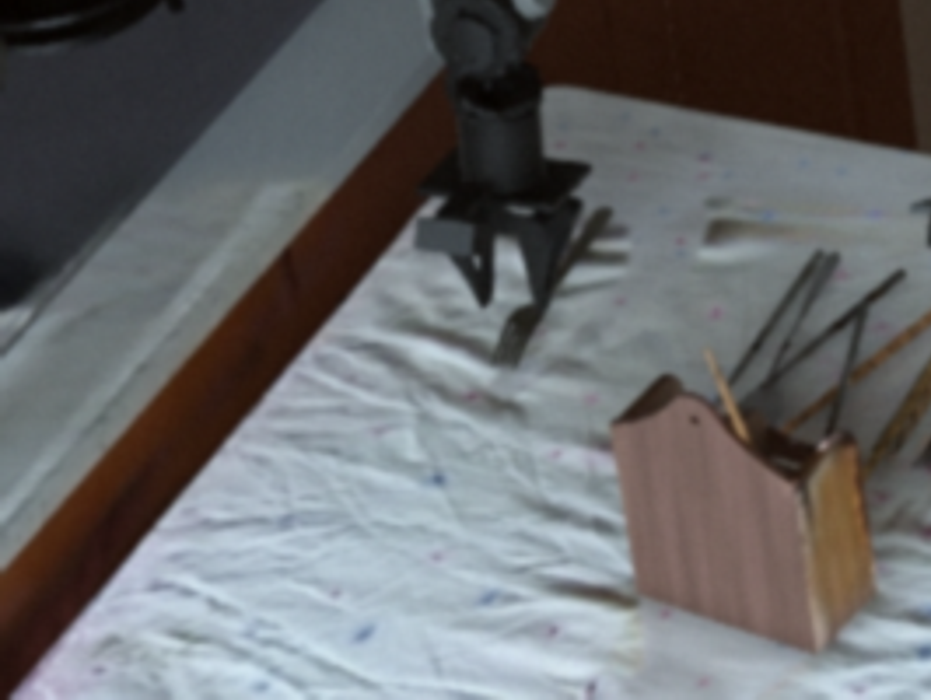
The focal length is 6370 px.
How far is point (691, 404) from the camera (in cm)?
402.5
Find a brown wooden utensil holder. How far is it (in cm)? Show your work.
Location: (785, 537)
Edge pixels: (616, 474), (871, 555)
Size in pixels = √((871 − 616)² + (555 − 474)²) = 268 px
Physical size ≈ 17.3 cm
Distance = focal length × physical size ÷ size in pixels = 6370 × 17.3 ÷ 268 = 411.2 cm
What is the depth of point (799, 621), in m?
4.08
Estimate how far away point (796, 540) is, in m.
4.04
